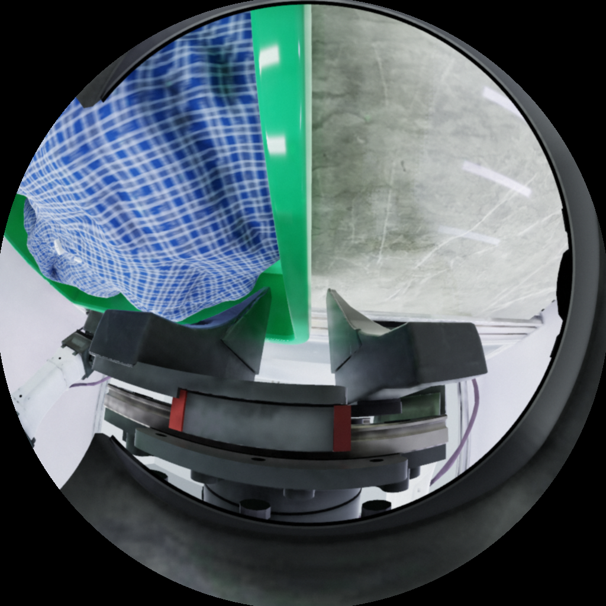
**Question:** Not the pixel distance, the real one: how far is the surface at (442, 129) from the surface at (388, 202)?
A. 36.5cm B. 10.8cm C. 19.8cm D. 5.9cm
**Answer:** D. 5.9cm

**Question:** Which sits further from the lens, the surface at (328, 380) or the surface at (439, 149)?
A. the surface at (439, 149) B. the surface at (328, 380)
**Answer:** B. the surface at (328, 380)

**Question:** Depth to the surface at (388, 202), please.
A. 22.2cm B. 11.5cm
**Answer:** B. 11.5cm

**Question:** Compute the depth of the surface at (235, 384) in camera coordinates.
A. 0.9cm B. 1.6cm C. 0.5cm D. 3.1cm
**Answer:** D. 3.1cm

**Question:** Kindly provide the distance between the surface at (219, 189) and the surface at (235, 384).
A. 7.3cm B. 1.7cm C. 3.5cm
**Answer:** A. 7.3cm

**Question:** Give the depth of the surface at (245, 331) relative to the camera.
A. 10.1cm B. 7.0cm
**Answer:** A. 10.1cm

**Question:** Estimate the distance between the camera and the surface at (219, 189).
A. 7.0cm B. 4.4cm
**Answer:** A. 7.0cm

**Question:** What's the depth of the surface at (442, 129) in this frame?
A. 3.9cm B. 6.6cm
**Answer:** B. 6.6cm

